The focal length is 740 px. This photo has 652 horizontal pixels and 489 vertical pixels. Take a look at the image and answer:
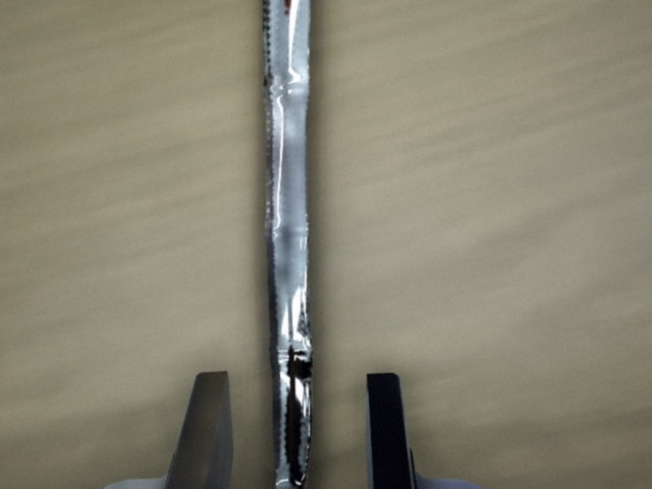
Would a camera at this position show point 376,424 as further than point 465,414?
No

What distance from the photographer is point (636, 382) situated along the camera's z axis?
0.169 metres

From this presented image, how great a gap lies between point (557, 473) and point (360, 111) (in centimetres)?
9.4

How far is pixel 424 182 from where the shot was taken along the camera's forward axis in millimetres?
169

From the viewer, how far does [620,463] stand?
16.9 cm

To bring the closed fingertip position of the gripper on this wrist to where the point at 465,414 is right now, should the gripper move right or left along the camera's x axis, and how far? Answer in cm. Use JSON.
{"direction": "right", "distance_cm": 3.7}

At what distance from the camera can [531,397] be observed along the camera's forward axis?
169mm

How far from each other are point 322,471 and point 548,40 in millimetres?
111

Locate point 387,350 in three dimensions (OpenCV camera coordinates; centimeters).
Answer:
(1.4, 2.4, 16.9)

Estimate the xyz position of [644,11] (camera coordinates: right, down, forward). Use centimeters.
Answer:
(7.3, -5.3, 17.0)

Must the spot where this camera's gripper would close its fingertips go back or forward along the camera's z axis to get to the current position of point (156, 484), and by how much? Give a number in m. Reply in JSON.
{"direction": "back", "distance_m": 0.030}

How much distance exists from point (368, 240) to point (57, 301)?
0.236ft

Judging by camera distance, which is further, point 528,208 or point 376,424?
point 528,208

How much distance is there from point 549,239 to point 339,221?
0.048 metres

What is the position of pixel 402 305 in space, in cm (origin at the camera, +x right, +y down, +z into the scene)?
(1.8, 1.4, 16.9)

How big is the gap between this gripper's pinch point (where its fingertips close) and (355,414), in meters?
0.024

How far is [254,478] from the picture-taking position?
0.169 meters

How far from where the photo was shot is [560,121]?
0.556 ft

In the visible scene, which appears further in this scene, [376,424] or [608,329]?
[608,329]

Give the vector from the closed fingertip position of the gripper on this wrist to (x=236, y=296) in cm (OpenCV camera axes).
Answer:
(-1.5, -2.2, 2.0)

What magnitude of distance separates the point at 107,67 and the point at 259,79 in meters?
0.035

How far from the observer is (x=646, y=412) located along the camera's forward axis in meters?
0.169

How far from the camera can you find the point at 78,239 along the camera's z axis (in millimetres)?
169

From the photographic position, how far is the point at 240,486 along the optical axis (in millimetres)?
169

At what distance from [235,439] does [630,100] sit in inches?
4.67
